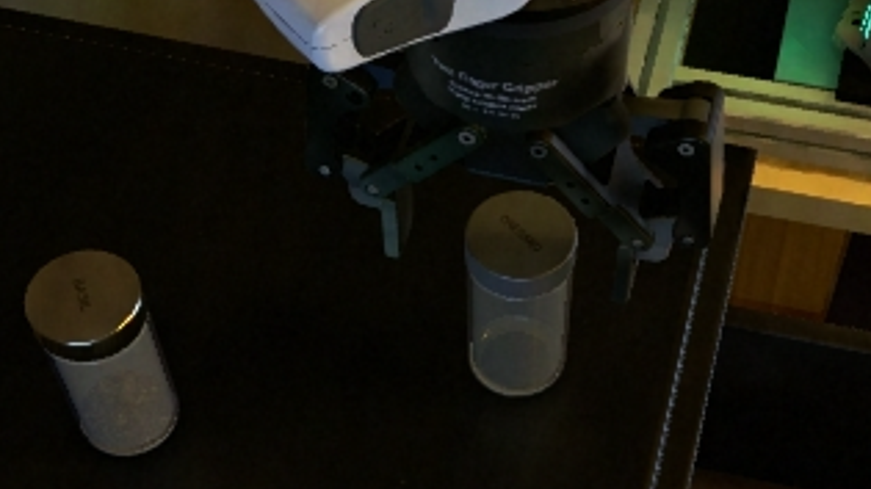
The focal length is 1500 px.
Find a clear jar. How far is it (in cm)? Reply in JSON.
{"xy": [515, 368], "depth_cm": 63.9}
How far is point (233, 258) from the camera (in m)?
0.701
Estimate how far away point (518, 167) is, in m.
0.534
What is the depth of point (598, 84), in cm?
47.7
